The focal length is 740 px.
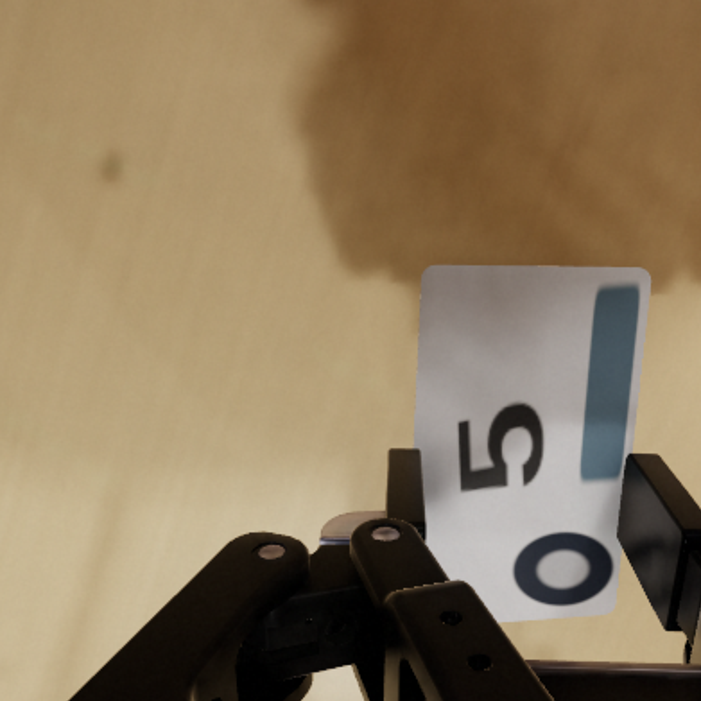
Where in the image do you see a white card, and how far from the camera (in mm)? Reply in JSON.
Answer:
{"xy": [553, 372], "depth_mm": 158}

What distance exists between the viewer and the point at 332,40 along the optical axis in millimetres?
222

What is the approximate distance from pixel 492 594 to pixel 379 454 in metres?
0.075

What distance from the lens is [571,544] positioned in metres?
0.164

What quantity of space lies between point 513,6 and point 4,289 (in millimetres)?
172

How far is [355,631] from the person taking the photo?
0.384 ft

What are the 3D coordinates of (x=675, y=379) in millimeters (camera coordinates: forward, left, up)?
(224, -102, -10)

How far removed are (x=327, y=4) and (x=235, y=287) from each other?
3.30 inches

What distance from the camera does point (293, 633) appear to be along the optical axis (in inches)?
4.49

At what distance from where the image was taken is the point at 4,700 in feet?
0.834

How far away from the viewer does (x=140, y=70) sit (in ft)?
0.746

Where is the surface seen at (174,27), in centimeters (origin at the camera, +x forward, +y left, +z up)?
(22.5, 4.9, 9.0)

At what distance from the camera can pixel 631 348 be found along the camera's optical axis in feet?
0.510

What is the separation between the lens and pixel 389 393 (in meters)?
0.232
